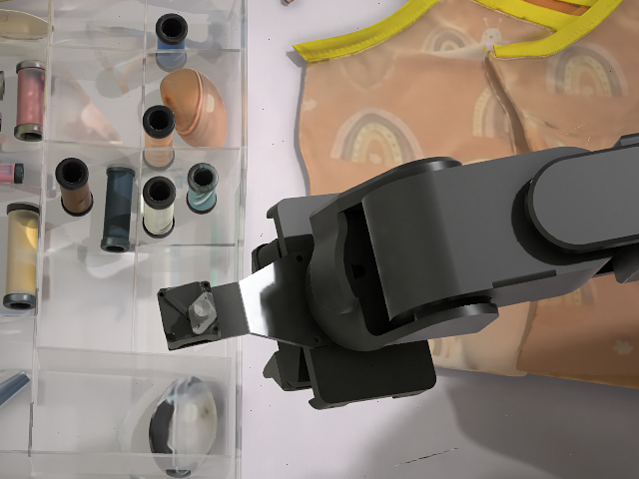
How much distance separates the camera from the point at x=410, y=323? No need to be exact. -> 1.1 meters.
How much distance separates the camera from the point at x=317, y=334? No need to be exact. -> 1.1 meters.
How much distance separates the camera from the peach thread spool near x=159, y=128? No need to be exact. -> 1.4 meters.
